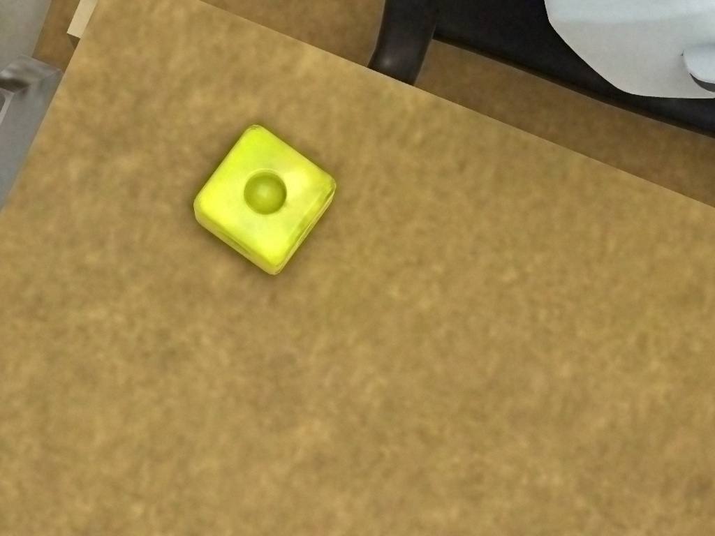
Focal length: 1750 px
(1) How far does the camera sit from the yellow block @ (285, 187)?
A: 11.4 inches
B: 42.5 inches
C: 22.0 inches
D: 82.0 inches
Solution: C: 22.0 inches
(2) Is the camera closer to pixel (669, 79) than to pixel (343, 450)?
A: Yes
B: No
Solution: A: Yes
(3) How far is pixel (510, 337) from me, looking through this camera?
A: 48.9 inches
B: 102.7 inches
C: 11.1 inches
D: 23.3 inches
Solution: D: 23.3 inches
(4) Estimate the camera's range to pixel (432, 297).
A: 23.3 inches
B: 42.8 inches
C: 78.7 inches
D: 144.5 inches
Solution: A: 23.3 inches
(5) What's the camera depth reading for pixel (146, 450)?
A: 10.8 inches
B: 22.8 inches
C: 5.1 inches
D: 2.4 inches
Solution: B: 22.8 inches
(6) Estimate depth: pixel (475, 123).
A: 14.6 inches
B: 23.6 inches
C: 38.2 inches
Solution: B: 23.6 inches
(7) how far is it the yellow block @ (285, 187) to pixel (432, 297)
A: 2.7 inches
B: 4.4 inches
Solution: A: 2.7 inches
